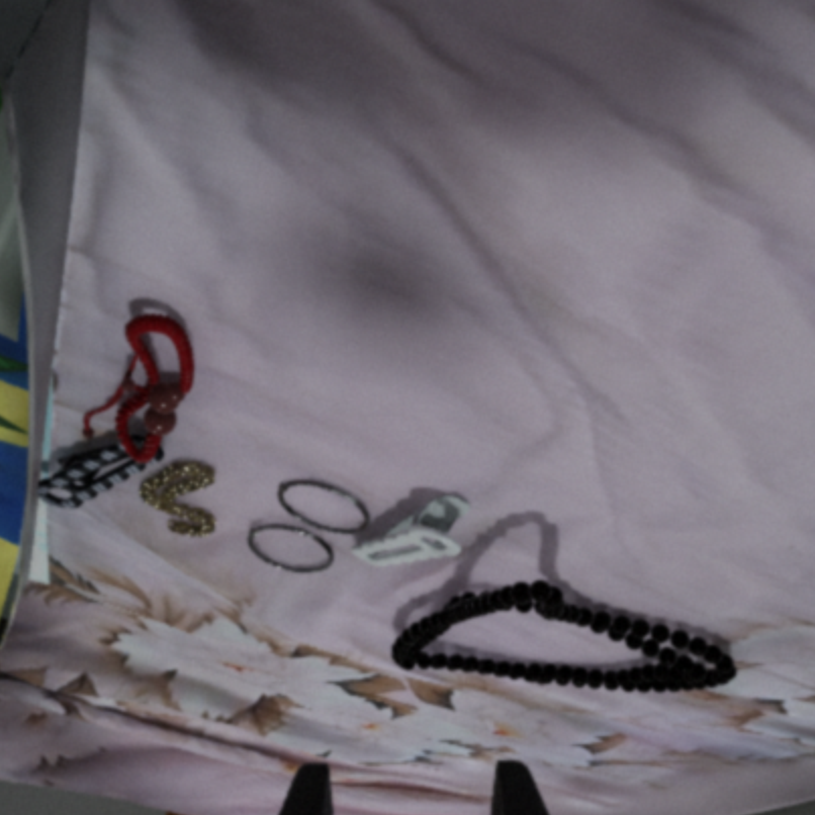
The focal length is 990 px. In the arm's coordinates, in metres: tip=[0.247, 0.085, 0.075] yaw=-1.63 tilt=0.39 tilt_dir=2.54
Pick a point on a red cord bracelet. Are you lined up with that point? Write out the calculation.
Red cord bracelet: pixel (162, 421)
Where the gripper would land: (539, 151)
Offset right in the picture ≈ -0.090 m
Offset up in the picture ≈ -0.110 m
Picture right, in the arm's axes = (cos(yaw), sin(yaw)) = (cos(-1.63), sin(-1.63)) = (-0.059, -0.998)
Picture up, in the arm's axes = (-sin(yaw), cos(yaw)) = (0.998, -0.059)
Move = offset right × picture right + offset up × picture up = -0.090 × (-0.059, -0.998) + (-0.110) × (0.998, -0.059) = (-0.104, 0.096) m
Target = tip + move = (0.247, 0.085) + (-0.104, 0.096) = (0.143, 0.181) m
Distance to move = √((-0.104)² + 0.096²) = 0.142 m
Lined up (within 0.02 m)? 0.142 ≥ 0.02, so no
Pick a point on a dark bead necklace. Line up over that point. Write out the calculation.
Dark bead necklace: pixel (688, 672)
Where the gripper would land: (539, 151)
Offset right in the picture ≈ 0.076 m
Offset up in the picture ≈ -0.198 m
Picture right, in the arm's axes = (cos(yaw), sin(yaw)) = (cos(-1.63), sin(-1.63)) = (-0.059, -0.998)
Picture up, in the arm's axes = (-sin(yaw), cos(yaw)) = (0.998, -0.059)
Move = offset right × picture right + offset up × picture up = 0.076 × (-0.059, -0.998) + (-0.198) × (0.998, -0.059) = (-0.202, -0.064) m
Target = tip + move = (0.247, 0.085) + (-0.202, -0.064) = (0.045, 0.021) m
Distance to move = √((-0.202)² + (-0.064)²) = 0.212 m
Lined up before the move (within 0.02 m)? 0.212 ≥ 0.02, so no
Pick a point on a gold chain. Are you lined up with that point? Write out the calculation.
Gold chain: pixel (205, 528)
Where the gripper would land: (539, 151)
Offset right in the picture ≈ -0.095 m
Offset up in the picture ≈ -0.194 m
Picture right, in the arm's axes = (cos(yaw), sin(yaw)) = (cos(-1.63), sin(-1.63)) = (-0.059, -0.998)
Picture up, in the arm's axes = (-sin(yaw), cos(yaw)) = (0.998, -0.059)
Move = offset right × picture right + offset up × picture up = -0.095 × (-0.059, -0.998) + (-0.194) × (0.998, -0.059) = (-0.188, 0.106) m
Target = tip + move = (0.247, 0.085) + (-0.188, 0.106) = (0.059, 0.191) m
Distance to move = √((-0.188)² + 0.106²) = 0.216 m
Lined up (within 0.02 m)? 0.216 ≥ 0.02, so no
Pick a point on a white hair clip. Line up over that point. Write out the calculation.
White hair clip: pixel (445, 508)
Where the gripper would land: (539, 151)
Offset right in the picture ≈ -0.011 m
Offset up in the picture ≈ -0.141 m
Picture right, in the arm's axes = (cos(yaw), sin(yaw)) = (cos(-1.63), sin(-1.63)) = (-0.059, -0.998)
Picture up, in the arm's axes = (-sin(yaw), cos(yaw)) = (0.998, -0.059)
Move = offset right × picture right + offset up × picture up = -0.011 × (-0.059, -0.998) + (-0.141) × (0.998, -0.059) = (-0.140, 0.019) m
Target = tip + move = (0.247, 0.085) + (-0.140, 0.019) = (0.107, 0.104) m
Distance to move = √((-0.140)² + 0.019²) = 0.141 m
Lined up before the move (within 0.02 m)? 0.141 ≥ 0.02, so no
